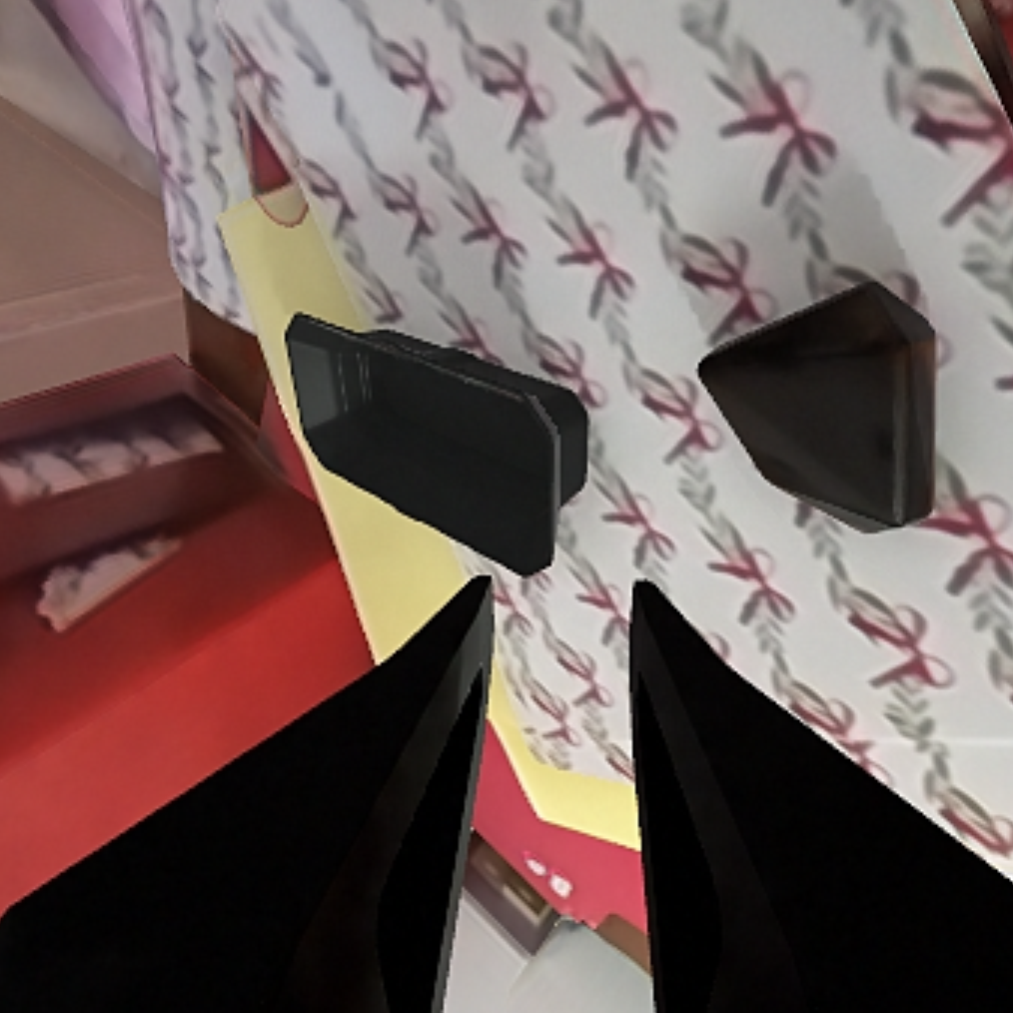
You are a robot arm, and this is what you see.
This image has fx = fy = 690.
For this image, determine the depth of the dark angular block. Roughly 0.121 m.
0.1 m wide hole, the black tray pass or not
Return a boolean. True
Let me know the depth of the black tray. Around 0.235 m.
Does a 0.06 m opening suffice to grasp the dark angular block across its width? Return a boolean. True
